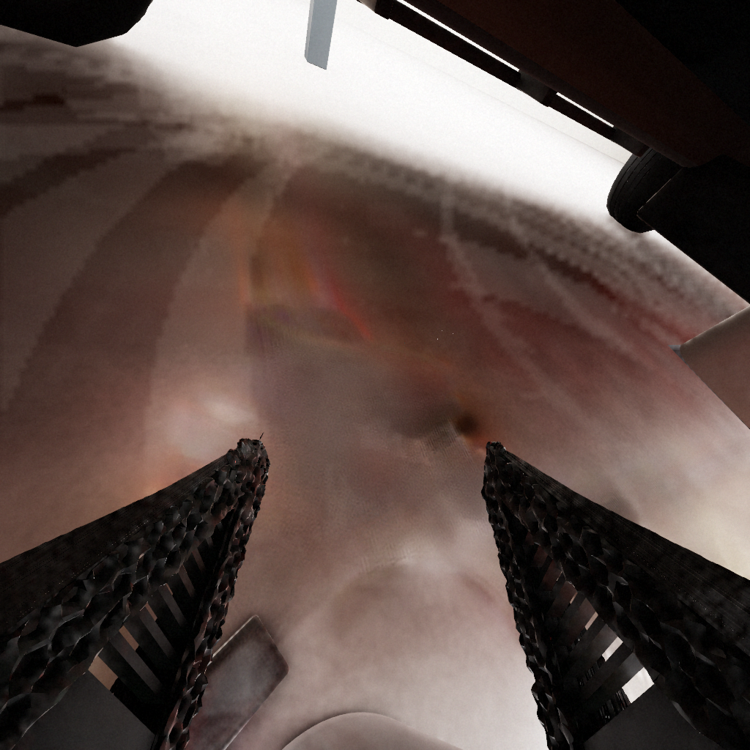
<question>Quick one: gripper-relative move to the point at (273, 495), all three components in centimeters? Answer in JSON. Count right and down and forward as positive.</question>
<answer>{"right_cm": -12.7, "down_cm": 23.0, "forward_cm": 17.3}</answer>
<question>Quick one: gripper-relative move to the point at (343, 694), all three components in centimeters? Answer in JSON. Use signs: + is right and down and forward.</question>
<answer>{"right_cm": -3.0, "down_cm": 33.6, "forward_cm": 2.9}</answer>
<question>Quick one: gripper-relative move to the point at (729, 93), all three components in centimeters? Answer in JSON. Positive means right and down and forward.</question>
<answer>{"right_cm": 24.6, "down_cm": -15.0, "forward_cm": 20.1}</answer>
